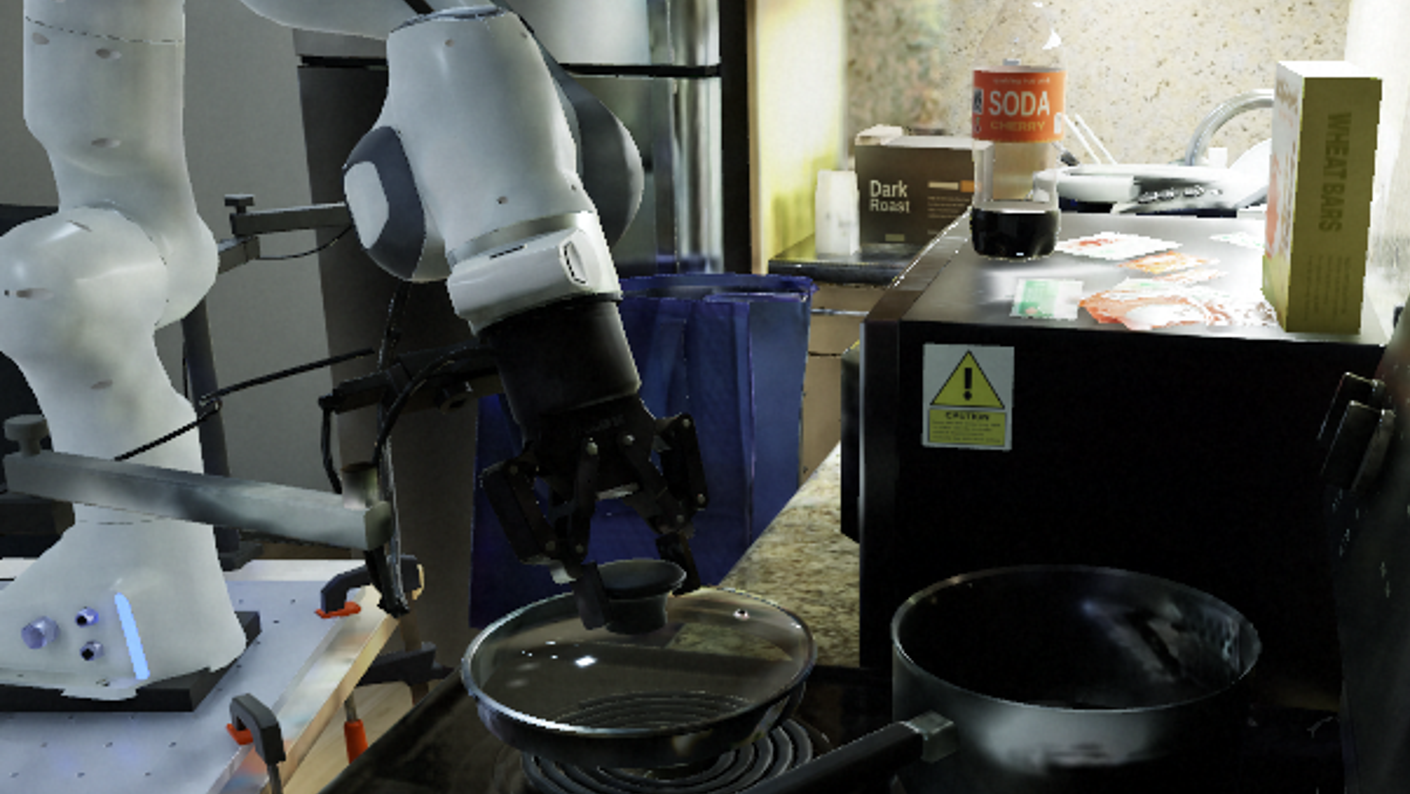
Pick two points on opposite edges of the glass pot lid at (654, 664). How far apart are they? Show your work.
Physical size ≈ 20.2 cm
Endpoints: (461, 664), (814, 664)
Size in pixels = 814 - 461 = 353 px
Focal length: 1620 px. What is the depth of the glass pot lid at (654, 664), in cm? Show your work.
Distance from the camera = focal length × physical size / size in pixels = 1620 × 20.2 / 353 = 92.7 cm
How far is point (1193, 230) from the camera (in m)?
1.396
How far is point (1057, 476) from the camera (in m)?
1.074
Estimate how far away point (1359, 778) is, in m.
0.647
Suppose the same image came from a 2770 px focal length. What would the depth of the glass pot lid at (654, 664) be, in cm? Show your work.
Distance from the camera = focal length × physical size / size in pixels = 2770 × 20.2 / 353 = 158.5 cm
